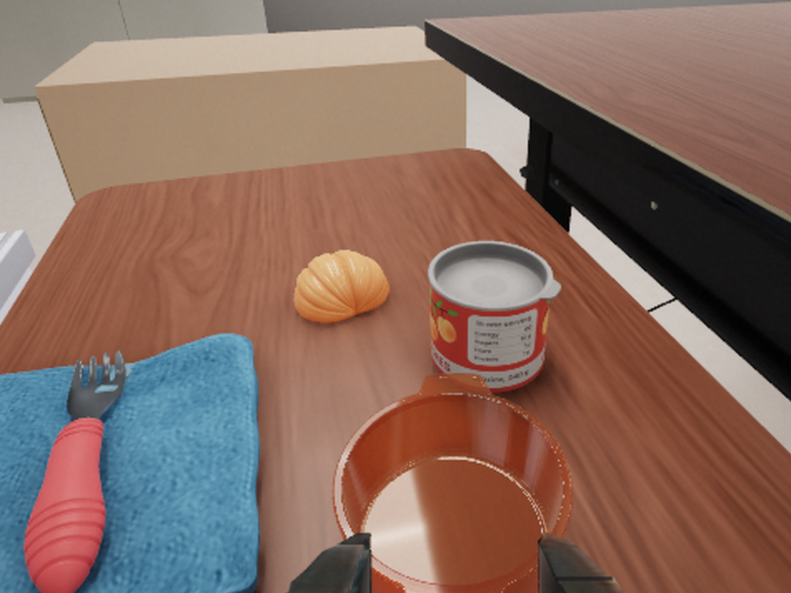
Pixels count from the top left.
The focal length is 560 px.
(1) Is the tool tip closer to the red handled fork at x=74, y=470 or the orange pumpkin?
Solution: The fingertips lie closer to one of the red handled fork and the orange pumpkin: the red handled fork.
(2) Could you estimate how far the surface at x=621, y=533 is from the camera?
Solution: Measured from the camera, the surface at x=621, y=533 is 22.7 centimeters away.
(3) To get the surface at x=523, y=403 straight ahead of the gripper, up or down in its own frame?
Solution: For pointing at the surface at x=523, y=403, the required vertical shift in the gripper's frame is up.
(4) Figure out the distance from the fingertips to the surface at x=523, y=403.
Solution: The gap between the jaw tips and the surface at x=523, y=403 is about 13.2 centimeters.
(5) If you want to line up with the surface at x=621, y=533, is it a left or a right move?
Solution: To center on the surface at x=621, y=533, the arm must translate right.
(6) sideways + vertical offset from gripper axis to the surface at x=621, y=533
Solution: The alignment correction needed for the surface at x=621, y=533 in the end effector's frame is 6.8 centimeters to the right and 1.3 centimeters down.
